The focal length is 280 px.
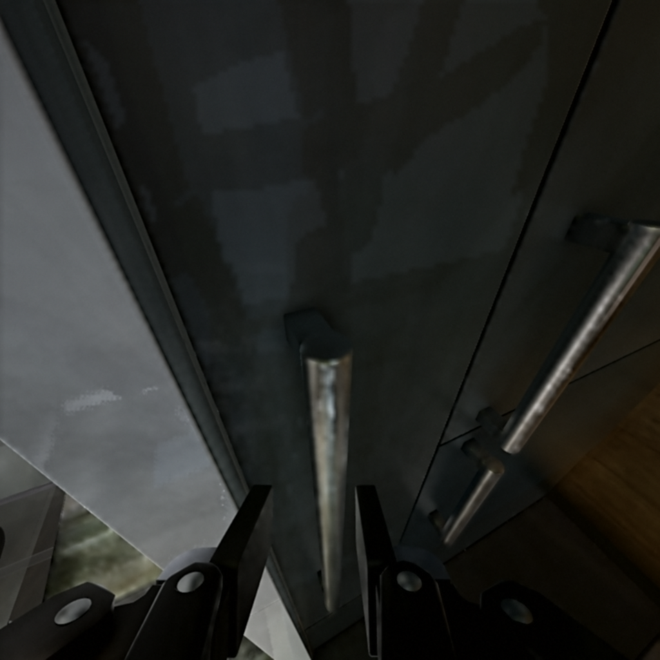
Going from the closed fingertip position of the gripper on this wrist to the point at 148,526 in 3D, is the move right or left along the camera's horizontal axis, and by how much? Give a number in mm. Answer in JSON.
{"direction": "left", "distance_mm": 62}

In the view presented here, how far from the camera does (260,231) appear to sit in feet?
0.268

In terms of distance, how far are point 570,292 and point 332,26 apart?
0.668 ft

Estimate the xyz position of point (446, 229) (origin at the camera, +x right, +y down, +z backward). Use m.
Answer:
(0.046, -0.040, -0.110)

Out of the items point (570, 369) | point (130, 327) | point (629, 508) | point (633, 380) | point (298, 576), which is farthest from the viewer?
point (629, 508)

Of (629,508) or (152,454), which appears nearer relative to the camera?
(152,454)

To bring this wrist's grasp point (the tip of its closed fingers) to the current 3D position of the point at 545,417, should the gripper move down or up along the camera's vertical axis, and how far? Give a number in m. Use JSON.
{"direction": "down", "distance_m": 0.038}

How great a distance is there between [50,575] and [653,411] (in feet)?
3.693

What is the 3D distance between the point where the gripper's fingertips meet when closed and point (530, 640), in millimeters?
69

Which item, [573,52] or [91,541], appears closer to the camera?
[573,52]

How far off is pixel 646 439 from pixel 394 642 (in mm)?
1017

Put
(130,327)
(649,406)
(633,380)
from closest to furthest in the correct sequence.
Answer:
(130,327) → (633,380) → (649,406)

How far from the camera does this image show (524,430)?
19.7 centimetres

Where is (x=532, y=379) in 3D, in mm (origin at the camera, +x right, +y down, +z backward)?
(178, 44, -243)

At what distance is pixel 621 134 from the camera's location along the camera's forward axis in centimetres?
12.1

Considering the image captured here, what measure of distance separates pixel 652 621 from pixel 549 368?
0.984m

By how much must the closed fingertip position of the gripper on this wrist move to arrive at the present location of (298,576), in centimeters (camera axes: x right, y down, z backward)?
(-2.6, 17.9, -17.6)

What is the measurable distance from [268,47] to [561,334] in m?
0.190

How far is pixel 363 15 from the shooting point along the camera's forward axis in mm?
65

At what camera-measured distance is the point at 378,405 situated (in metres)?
0.162

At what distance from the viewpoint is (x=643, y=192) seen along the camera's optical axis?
6.05 inches

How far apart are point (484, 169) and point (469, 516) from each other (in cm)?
32.3

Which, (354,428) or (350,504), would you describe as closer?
(354,428)

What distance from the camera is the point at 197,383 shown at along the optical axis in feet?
0.349

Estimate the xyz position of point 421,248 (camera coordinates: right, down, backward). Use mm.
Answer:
(36, -33, -110)

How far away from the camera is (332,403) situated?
0.285 ft

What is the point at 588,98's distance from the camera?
104 millimetres
